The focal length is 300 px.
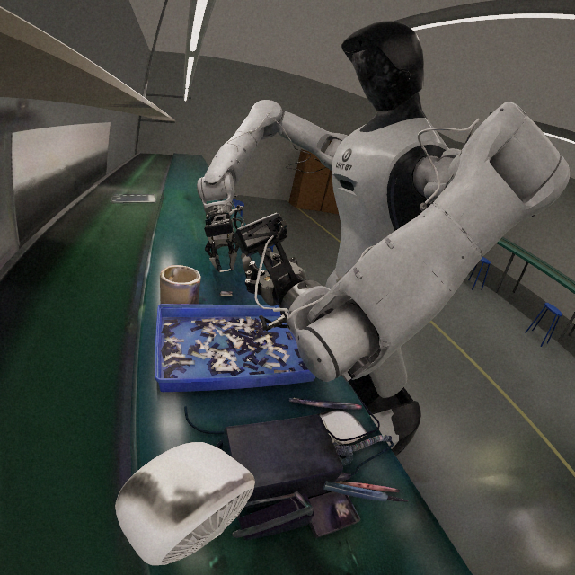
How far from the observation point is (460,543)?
0.839 m

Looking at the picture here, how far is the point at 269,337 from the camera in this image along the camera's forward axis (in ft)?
2.344

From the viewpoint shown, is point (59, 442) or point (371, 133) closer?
point (59, 442)

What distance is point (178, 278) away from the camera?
0.768 meters

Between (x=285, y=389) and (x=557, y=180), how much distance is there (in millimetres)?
579

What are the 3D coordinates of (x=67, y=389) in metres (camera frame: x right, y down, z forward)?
(-0.449, 0.208, 0.464)

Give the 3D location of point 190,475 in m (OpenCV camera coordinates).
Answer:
(-0.086, 0.167, 0.216)

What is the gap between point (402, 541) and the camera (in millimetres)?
322

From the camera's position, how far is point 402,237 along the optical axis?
0.287m

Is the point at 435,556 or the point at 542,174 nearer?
the point at 542,174

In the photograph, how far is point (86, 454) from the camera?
36.8 cm

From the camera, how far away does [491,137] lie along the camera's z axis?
0.218 m

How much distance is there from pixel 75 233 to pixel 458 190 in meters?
1.401

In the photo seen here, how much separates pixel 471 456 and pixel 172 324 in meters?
1.762

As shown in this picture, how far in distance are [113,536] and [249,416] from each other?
32.8 cm

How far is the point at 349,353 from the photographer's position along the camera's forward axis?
0.331 meters

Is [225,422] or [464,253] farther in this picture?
[225,422]

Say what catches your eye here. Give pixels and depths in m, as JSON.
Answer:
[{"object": "beige pot", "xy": [178, 288], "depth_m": 0.679}, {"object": "white desk fan", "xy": [199, 482], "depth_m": 0.213}, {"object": "blue tray", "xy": [174, 311], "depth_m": 0.693}]
